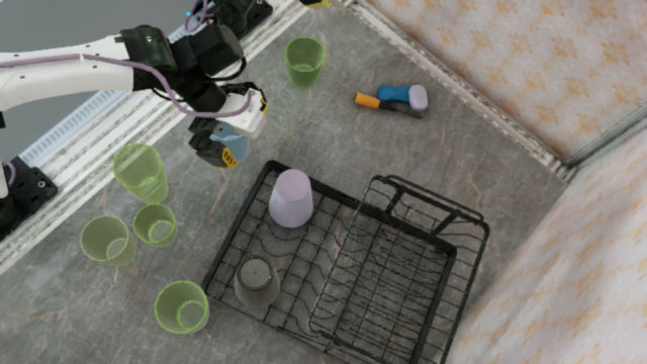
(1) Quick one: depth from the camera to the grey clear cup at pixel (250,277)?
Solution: 34.9in
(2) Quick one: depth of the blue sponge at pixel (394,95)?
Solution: 47.1in
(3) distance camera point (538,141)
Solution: 49.7in
